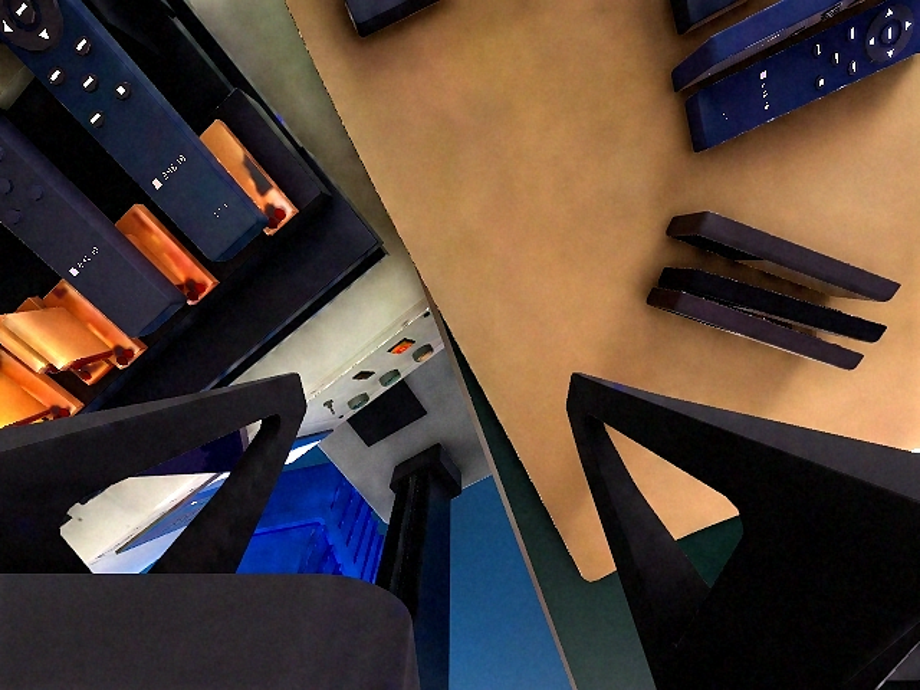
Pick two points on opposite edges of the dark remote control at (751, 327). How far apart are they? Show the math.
Physical size ~ 15.5 cm
Endpoints: (650, 293), (858, 363)
Size in pixels = sqrt((858 - 650)**2 + (363 - 293)**2) = 219 px
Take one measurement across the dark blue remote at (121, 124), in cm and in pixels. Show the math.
Physical size ~ 3.6 cm
Endpoints: (100, 144), (158, 90)
Size in pixels = sqrt((158 - 100)**2 + (144 - 90)**2) = 79 px
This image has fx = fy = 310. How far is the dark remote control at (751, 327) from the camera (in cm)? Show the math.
Depth = focal length * physical size / size in pixels = 310 * 15.5 / 219 = 21.9 cm
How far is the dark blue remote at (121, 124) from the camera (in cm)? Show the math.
Depth = focal length * physical size / size in pixels = 310 * 3.6 / 79 = 14.1 cm
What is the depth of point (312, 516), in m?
0.847
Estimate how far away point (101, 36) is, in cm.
13.1
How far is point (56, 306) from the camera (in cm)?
19.0
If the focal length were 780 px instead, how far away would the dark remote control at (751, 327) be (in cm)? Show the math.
Depth = focal length * physical size / size in pixels = 780 * 15.5 / 219 = 55.2 cm
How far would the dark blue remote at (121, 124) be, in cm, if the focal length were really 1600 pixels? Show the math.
Depth = focal length * physical size / size in pixels = 1600 * 3.6 / 79 = 72.9 cm
